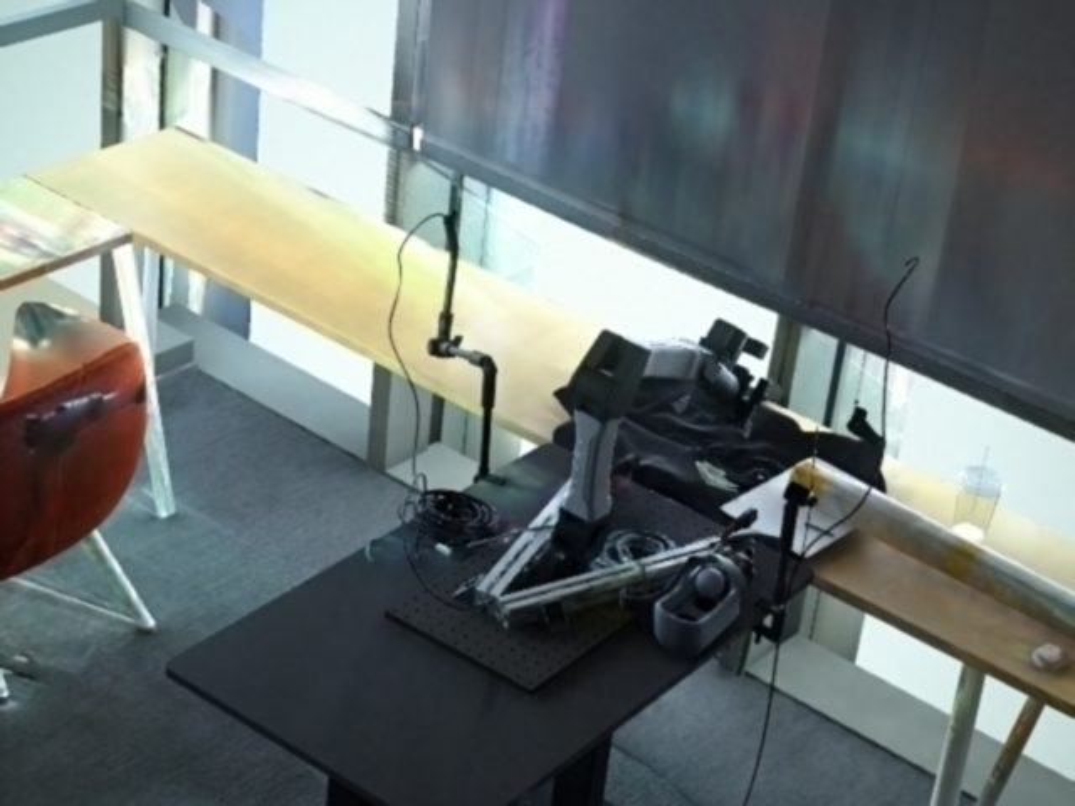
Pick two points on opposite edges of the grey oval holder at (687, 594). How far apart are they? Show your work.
Real span ≈ 17.5 cm
Edges: (651, 631), (725, 557)
Span in pixels = √((725 - 651)² + (631 - 557)²) = 105 px
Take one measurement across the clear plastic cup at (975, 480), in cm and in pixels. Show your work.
Real span ≈ 8.9 cm
Edges: (955, 477), (1004, 485)
Span in pixels = √((1004 - 955)² + (485 - 477)²) = 50 px
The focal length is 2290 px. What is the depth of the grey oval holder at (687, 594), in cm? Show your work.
Distance = focal length × real span / span in pixels = 2290 × 17.5 / 105 = 381.7 cm
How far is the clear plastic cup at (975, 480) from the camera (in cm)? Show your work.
Distance = focal length × real span / span in pixels = 2290 × 8.9 / 50 = 407.6 cm
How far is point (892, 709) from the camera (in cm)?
487.3
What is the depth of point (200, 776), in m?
4.477
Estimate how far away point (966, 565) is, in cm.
401.0
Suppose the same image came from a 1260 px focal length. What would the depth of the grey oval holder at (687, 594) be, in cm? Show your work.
Distance = focal length × real span / span in pixels = 1260 × 17.5 / 105 = 210.0 cm
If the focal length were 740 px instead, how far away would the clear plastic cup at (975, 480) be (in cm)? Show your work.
Distance = focal length × real span / span in pixels = 740 × 8.9 / 50 = 131.7 cm
